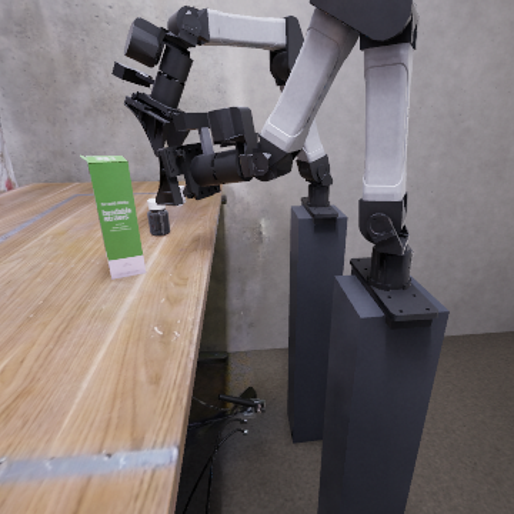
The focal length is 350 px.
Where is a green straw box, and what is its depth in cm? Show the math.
Position in the image: (109, 186)
Edges: (103, 155), (133, 275)
Apparent size = sqrt((133 - 103)^2 + (275 - 155)^2) = 124 px
Actual size: about 20.6 cm
Depth = focal length * actual size / apparent size = 350 * 20.6 / 124 = 58.1 cm
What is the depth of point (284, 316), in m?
1.754
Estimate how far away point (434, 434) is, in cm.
134.8
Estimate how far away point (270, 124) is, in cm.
53.0
